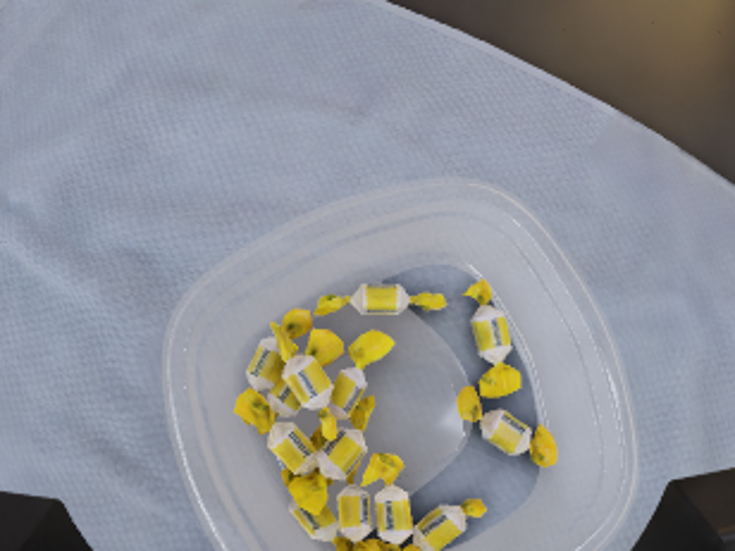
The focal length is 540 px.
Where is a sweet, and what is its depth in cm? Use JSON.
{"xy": [304, 373], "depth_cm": 22.4}
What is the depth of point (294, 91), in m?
0.279
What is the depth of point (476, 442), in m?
0.243
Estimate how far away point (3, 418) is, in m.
0.239
